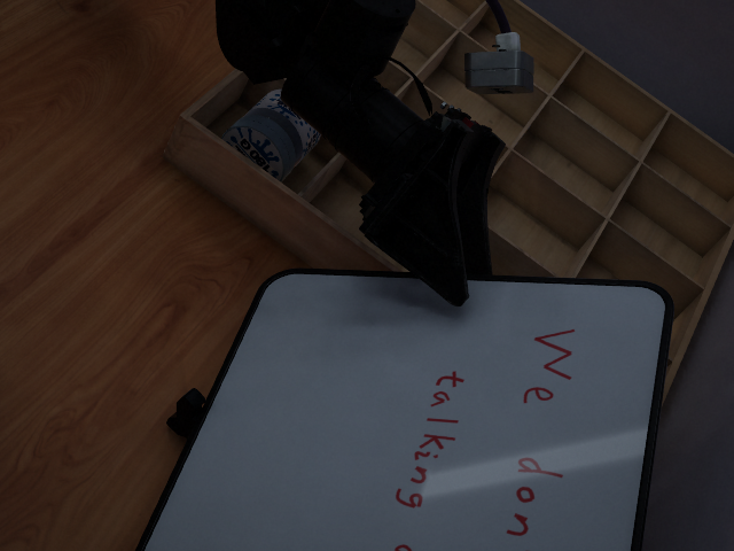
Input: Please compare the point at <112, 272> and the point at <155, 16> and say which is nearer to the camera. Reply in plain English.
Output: When the point at <112, 272> and the point at <155, 16> are compared by distance to the camera, the closer is the point at <112, 272>.
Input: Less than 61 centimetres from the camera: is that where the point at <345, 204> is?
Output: no
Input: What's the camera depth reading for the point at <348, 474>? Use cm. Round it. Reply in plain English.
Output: The distance from the camera to the point at <348, 474> comes out to 78 centimetres.
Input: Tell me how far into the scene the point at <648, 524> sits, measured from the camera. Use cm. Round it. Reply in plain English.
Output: The estimated depth of the point at <648, 524> from the camera is 87 centimetres.
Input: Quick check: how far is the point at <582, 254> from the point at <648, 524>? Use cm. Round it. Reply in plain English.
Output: The 3D distance between the point at <582, 254> and the point at <648, 524> comes to 30 centimetres.
